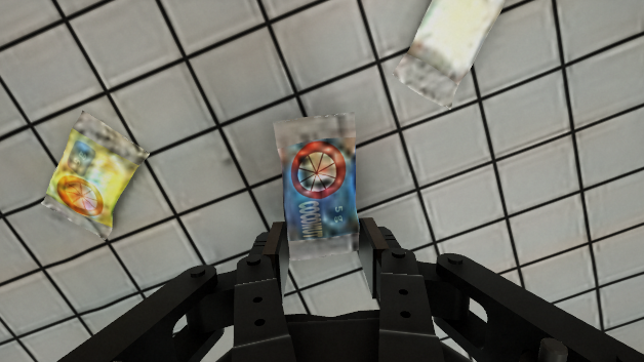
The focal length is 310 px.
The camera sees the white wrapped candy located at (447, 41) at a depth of 0.155 m.
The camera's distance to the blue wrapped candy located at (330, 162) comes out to 0.141 m.
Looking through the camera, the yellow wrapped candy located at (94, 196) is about 0.172 m away.
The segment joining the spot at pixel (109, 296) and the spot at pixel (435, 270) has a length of 0.205 m.
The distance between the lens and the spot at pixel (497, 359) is 0.087 m.
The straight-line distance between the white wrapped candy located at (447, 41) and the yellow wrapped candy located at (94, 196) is 0.207 m.
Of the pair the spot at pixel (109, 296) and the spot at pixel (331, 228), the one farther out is the spot at pixel (109, 296).
